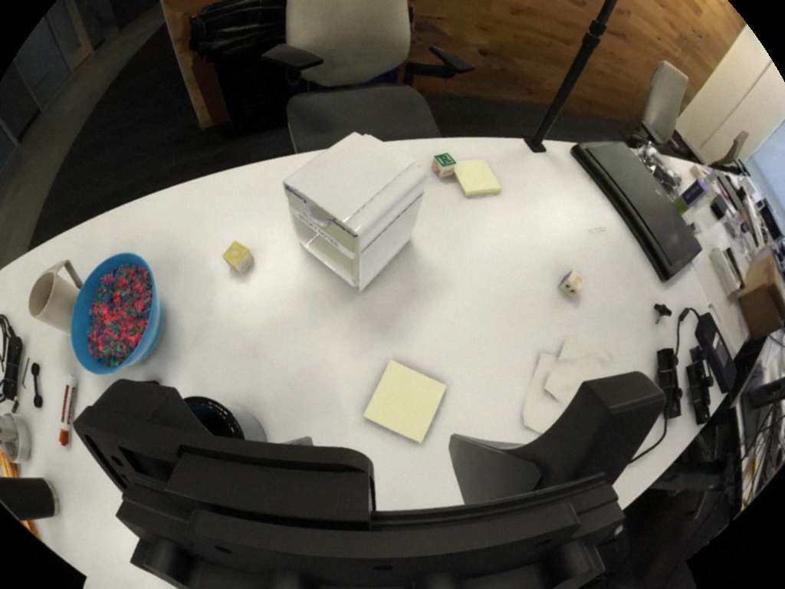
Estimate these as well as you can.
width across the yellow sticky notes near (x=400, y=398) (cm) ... 7.7
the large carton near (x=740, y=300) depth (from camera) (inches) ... 20.9
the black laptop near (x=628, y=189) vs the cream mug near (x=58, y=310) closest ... cream mug
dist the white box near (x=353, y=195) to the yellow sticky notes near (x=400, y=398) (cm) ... 23.4
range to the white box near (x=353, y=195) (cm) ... 30.0
